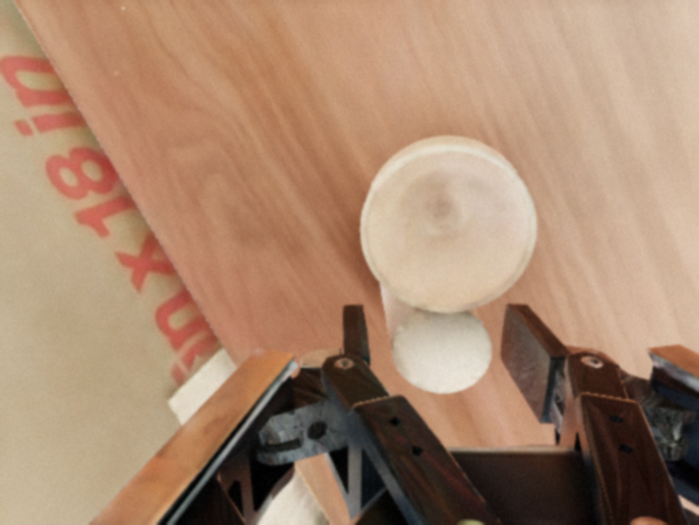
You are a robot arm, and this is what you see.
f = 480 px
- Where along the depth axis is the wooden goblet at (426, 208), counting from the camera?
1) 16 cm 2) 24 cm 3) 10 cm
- 1) 16 cm
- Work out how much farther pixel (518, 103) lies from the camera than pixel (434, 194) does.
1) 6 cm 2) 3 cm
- 2) 3 cm
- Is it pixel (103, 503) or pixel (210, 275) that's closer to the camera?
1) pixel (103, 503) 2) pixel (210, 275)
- 1) pixel (103, 503)
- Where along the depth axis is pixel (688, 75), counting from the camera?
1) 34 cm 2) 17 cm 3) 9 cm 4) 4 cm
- 2) 17 cm
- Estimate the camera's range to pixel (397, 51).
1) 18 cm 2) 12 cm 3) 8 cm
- 1) 18 cm
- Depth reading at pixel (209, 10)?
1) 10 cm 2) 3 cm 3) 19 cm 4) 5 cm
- 3) 19 cm
